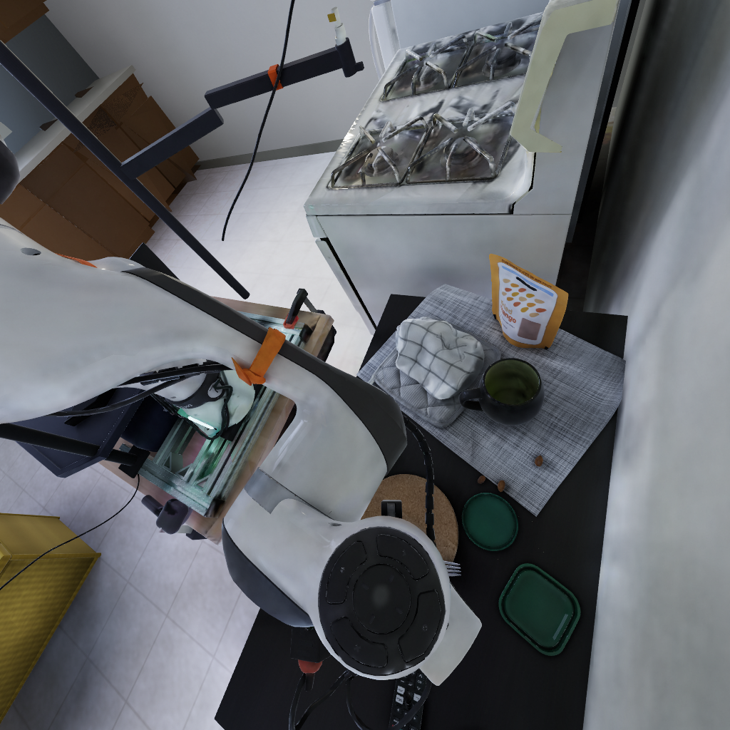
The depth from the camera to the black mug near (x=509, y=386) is 24.8 inches.
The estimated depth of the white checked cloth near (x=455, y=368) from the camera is 24.9 inches.
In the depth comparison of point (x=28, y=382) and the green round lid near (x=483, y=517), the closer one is point (x=28, y=382).
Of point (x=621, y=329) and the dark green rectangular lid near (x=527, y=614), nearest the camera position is the dark green rectangular lid near (x=527, y=614).
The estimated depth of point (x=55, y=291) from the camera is 7.0 inches.
